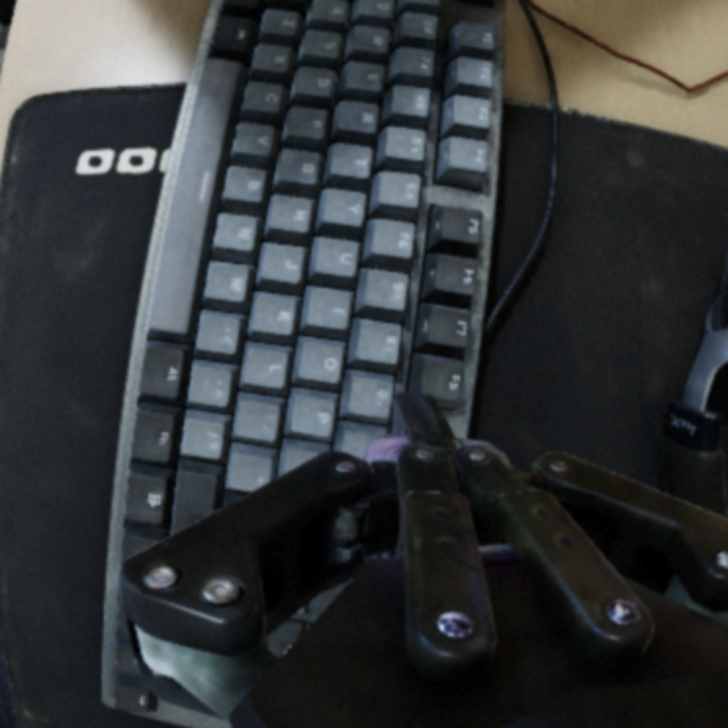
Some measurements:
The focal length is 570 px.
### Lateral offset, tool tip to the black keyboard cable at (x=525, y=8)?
Right: 81 millimetres

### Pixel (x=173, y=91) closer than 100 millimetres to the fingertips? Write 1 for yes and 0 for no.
0

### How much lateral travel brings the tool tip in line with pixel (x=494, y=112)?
Right: 46 millimetres

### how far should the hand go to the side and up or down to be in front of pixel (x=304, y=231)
Left: 32 millimetres / up: 50 millimetres

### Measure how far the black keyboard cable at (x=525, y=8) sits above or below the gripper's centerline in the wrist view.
Up: 166 millimetres

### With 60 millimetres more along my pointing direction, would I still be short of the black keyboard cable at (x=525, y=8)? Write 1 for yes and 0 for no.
1

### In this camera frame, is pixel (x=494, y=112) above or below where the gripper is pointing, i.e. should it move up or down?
Up

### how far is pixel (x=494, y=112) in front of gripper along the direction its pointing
Approx. 79 millimetres

